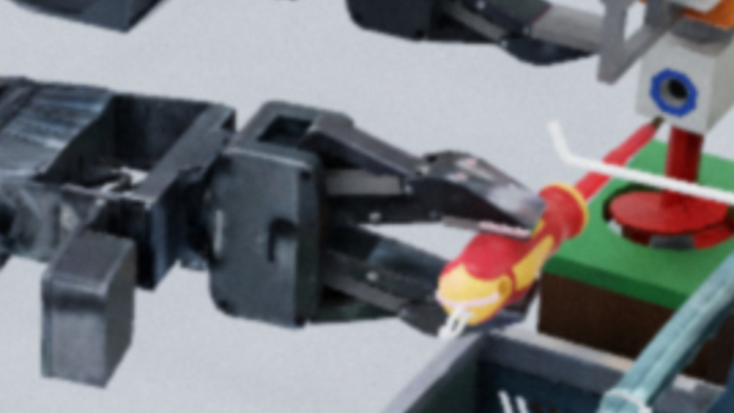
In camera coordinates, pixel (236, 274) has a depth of 1.47 m.
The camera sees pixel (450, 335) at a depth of 1.40 m.
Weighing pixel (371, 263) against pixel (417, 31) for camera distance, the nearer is pixel (371, 263).
